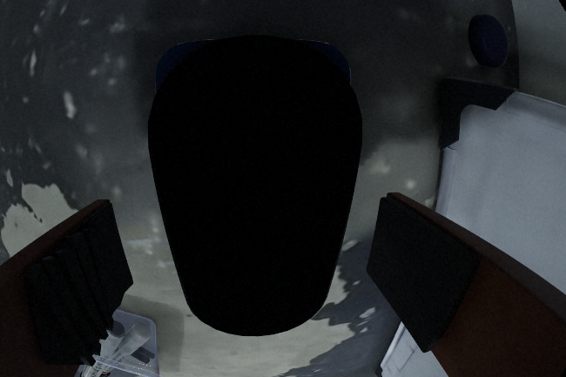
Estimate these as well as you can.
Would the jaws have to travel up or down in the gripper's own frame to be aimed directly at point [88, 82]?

To aim directly at point [88, 82], the end effector must shift, in its own frame, up.

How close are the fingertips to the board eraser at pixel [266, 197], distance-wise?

Looks like 1.3 centimeters.

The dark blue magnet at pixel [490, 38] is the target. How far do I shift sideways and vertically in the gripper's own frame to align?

The alignment correction needed for the dark blue magnet at pixel [490, 38] in the gripper's own frame is 13.2 centimeters right and 9.1 centimeters up.

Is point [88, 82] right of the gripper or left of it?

Confirmed: left.

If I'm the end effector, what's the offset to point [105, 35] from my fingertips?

6.4 centimeters left, 7.6 centimeters up and 4.5 centimeters forward to get there.

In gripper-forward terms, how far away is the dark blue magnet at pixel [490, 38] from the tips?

Approx. 2.8 centimeters.

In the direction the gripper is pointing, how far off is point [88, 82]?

4.9 centimeters along the approach axis.

